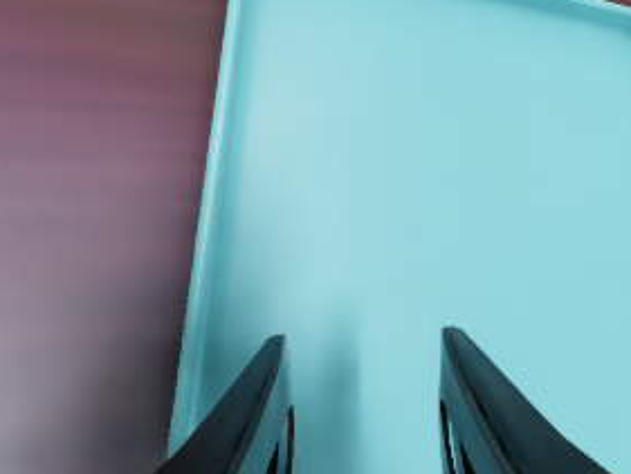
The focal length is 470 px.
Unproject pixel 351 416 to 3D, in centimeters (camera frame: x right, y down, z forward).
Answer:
(1.3, 5.2, 16.9)

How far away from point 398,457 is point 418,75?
0.440 feet

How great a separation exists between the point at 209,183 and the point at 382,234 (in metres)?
0.07

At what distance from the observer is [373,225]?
0.17 m

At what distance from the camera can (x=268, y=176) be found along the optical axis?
6.40 inches

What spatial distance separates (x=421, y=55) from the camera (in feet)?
0.58

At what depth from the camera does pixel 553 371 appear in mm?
188

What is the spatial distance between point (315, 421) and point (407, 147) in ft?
0.32

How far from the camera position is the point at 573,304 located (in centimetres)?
19.1

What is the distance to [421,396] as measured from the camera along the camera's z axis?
175 mm

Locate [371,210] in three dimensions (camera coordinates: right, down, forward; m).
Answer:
(0.022, -0.014, 0.171)

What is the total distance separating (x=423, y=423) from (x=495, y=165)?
97 millimetres

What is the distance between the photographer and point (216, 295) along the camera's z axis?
15.8cm

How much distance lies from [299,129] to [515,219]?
0.310 ft

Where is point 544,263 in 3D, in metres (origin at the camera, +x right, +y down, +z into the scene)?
(0.093, 0.007, 0.188)

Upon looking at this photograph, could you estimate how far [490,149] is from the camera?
18.4 cm

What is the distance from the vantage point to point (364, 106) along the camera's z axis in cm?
17.1
